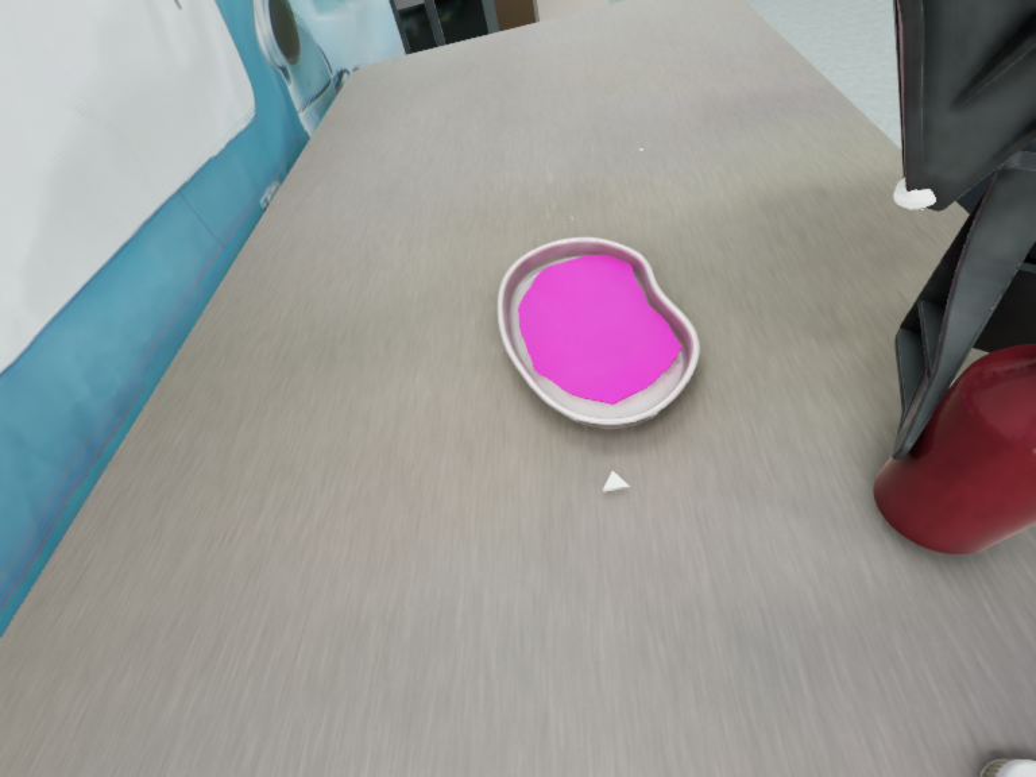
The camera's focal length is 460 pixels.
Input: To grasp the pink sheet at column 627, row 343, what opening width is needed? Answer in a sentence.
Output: To grasp the pink sheet, the gripper must open about 10.5 cm.
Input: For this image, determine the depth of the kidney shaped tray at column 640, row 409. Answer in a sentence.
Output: The distance between the camera and the kidney shaped tray at column 640, row 409 comes out to 31.0 cm.
